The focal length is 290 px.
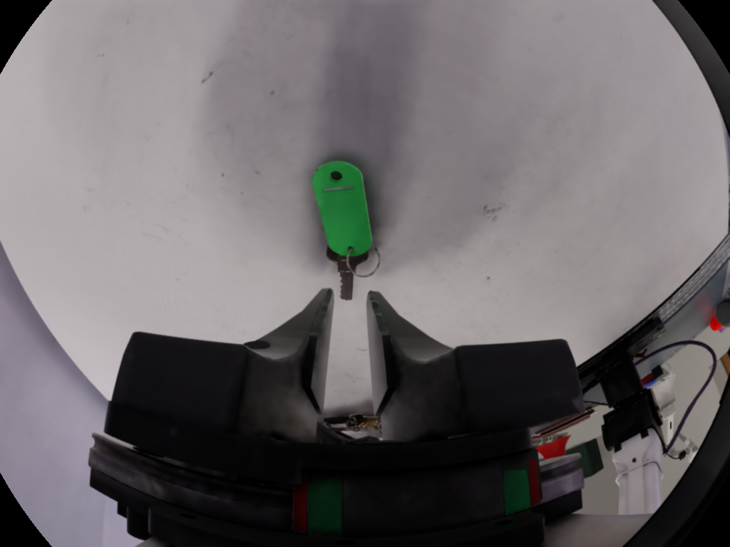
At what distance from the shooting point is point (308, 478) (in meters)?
0.025

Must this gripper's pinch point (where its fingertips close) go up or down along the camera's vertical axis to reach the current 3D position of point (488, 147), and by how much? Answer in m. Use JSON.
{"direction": "up", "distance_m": 0.061}

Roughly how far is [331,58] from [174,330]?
0.757 feet

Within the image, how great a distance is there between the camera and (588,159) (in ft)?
0.349

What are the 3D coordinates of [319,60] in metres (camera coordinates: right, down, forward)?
(-0.016, -0.076, 0.082)

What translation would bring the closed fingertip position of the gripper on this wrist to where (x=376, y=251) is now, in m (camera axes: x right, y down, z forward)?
(0.013, -0.018, 0.006)

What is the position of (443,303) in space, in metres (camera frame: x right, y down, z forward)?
(0.051, 0.019, 0.183)

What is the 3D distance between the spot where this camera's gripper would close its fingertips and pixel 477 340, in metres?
0.138

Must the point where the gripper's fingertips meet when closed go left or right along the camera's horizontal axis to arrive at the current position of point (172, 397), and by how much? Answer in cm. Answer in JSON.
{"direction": "left", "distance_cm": 1.8}

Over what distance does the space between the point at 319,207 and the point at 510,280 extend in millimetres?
128

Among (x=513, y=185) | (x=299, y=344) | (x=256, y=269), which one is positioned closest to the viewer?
(x=299, y=344)

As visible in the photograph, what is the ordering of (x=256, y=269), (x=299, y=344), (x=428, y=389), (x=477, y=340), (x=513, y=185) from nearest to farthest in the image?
(x=428, y=389), (x=299, y=344), (x=513, y=185), (x=256, y=269), (x=477, y=340)

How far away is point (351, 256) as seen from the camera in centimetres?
14.3

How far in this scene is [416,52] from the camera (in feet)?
0.263

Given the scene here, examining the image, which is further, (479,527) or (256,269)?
(256,269)

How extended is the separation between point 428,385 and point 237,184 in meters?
0.115

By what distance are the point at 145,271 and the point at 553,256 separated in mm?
267

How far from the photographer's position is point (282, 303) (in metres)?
0.178

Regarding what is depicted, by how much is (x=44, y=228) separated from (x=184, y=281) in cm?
13.8

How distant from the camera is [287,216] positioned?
13.2 centimetres

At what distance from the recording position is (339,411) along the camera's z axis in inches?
13.58

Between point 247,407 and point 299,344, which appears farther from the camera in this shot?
point 299,344

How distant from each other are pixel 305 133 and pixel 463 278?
12.0cm

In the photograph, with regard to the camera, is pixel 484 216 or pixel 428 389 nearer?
pixel 428 389

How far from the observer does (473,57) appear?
0.080 m

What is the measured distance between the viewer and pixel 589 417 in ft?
1.893

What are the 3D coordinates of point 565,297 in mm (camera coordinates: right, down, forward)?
(159, 19, 188)
